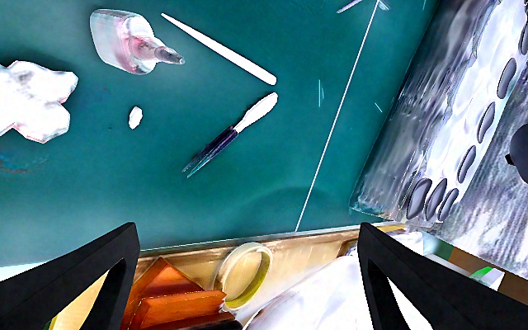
From the tips of the fingers, how far is it to the yellowish tape roll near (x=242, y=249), in centimetres?

29.9 cm

Is the fingertip distance to the white wad near (x=24, y=91) shorter than 40 cm?

yes

What do the fingertips have to move, sideways, up/down and forward/back, to reach the small white glue bottle near (x=134, y=40), in centimetres?

left by 7.0 cm / up by 5.6 cm / forward by 10.7 cm

Does the point at (x=314, y=290) lie closer than 60 cm to the tips of the claw?

yes

Aligning with the point at (x=148, y=299). Lateral correction? Vertical correction, in centimetres?

left by 9.9 cm / down by 17.3 cm

From the fingertips, how would one move along the gripper's axes to arrive at the point at (x=149, y=241), in centimetres?

left by 10.4 cm / down by 13.9 cm / forward by 15.9 cm

